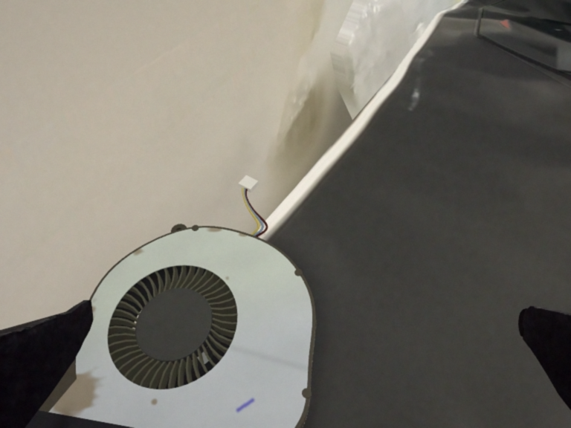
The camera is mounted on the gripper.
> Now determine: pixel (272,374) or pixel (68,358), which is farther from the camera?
Pixel (272,374).
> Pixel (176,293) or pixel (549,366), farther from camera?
Pixel (176,293).
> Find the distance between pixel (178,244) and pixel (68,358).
8.1 centimeters.
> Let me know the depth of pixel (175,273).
15.7 centimeters.
